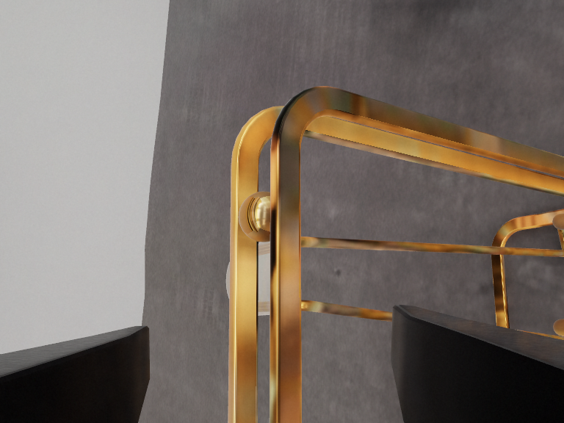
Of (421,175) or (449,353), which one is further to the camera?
(421,175)

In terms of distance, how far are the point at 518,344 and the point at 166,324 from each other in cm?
48.4

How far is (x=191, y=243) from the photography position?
0.50 m

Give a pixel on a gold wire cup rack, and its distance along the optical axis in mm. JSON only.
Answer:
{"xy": [262, 271], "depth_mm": 155}

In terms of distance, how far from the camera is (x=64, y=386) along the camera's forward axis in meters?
0.07

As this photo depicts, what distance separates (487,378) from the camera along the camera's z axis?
63 millimetres

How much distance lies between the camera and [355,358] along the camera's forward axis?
1.053 feet

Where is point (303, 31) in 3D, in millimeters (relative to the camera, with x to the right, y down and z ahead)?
(15, -126, 394)

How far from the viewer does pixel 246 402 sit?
0.10 m

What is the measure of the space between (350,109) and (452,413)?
0.202 ft

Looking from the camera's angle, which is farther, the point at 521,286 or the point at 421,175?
the point at 421,175

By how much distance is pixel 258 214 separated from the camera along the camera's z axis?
3.98 inches

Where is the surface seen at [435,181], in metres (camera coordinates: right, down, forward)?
(0.079, -0.015, 0.288)

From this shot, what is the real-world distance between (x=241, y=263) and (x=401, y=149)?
0.180 feet

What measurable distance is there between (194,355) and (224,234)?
108mm

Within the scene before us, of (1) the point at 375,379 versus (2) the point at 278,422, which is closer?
(2) the point at 278,422

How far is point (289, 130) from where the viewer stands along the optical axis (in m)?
0.10

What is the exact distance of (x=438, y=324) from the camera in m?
0.08
